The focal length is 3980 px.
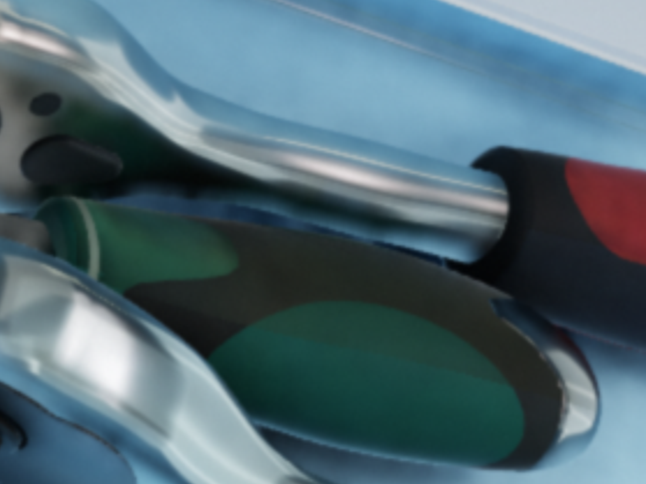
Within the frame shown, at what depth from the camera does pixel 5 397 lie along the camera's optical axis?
14.76 inches

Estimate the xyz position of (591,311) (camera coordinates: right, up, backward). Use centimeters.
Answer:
(3.0, -0.8, -44.0)

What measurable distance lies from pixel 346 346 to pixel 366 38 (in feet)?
0.206

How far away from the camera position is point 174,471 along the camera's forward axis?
0.382 m

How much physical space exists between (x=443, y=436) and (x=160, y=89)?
47 mm

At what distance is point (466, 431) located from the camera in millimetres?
414

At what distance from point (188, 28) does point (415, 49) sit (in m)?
0.032

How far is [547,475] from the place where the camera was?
0.443 metres

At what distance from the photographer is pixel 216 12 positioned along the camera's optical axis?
1.464 ft

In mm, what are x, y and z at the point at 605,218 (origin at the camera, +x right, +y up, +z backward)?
(31, 3, -435)

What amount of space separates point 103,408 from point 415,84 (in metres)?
0.095

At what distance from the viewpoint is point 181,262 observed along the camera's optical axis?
402 mm

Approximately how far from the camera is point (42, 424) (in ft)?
1.241

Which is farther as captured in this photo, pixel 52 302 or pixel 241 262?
pixel 241 262

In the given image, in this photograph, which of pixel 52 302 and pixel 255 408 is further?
pixel 255 408

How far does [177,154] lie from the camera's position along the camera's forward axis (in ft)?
1.338

